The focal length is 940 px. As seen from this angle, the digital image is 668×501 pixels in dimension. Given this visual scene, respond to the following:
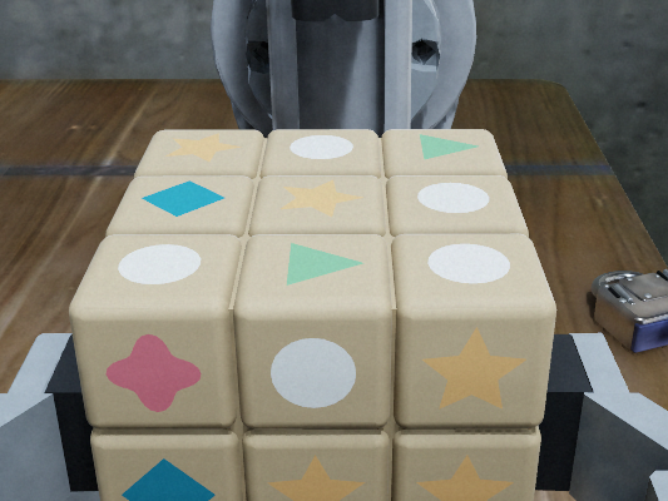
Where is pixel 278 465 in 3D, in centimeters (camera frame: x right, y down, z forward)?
(-0.7, 2.7, 11.7)

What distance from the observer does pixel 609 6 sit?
88.0cm

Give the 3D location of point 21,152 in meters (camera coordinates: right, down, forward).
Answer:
(-0.252, -0.079, 0.762)

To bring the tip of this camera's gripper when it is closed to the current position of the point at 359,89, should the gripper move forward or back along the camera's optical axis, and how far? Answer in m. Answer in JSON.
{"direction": "forward", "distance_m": 0.099}

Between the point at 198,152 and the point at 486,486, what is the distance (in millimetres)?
66

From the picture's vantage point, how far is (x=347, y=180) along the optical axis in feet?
0.45

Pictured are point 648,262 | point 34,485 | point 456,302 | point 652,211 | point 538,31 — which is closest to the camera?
point 456,302

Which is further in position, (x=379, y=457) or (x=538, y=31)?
(x=538, y=31)

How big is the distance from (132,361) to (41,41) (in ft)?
2.86

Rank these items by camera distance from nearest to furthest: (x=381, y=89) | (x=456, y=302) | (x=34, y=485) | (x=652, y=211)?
1. (x=456, y=302)
2. (x=34, y=485)
3. (x=381, y=89)
4. (x=652, y=211)

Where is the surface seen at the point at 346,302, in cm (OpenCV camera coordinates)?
(0.1, 0.6, 10.7)

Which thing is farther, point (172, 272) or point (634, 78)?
point (634, 78)

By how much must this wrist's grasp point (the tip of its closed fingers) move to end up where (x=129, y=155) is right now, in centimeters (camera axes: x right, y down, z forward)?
(-16.1, -9.4, 60.3)

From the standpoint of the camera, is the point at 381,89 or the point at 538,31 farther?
the point at 538,31

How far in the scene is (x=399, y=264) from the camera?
114mm

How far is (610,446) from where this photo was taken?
125 mm

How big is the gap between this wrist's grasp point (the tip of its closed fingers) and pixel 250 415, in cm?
3.6

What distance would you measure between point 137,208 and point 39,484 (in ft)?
0.13

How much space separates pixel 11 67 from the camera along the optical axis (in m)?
0.93

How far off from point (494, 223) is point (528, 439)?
0.03 meters

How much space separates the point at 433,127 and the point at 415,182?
19.4 centimetres

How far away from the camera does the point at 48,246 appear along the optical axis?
617 millimetres

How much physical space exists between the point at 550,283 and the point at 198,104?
417 millimetres

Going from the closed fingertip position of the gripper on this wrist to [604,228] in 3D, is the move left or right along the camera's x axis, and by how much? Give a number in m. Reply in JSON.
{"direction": "right", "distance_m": 0.183}

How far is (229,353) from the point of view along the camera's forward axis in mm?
110

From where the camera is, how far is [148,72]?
36.38 inches

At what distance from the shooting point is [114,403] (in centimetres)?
11.3
